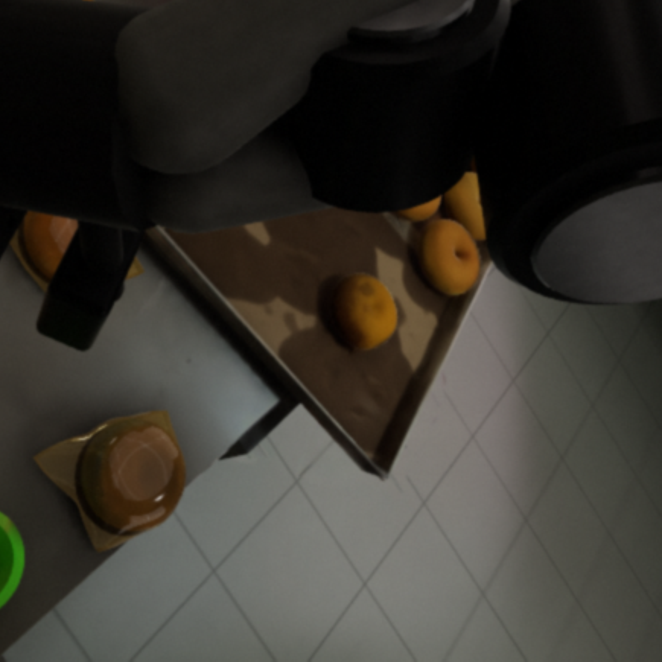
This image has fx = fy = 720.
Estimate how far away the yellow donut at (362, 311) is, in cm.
73.9
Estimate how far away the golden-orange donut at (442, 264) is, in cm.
84.2
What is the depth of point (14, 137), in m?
0.171
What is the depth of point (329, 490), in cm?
165.5
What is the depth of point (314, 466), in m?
1.651
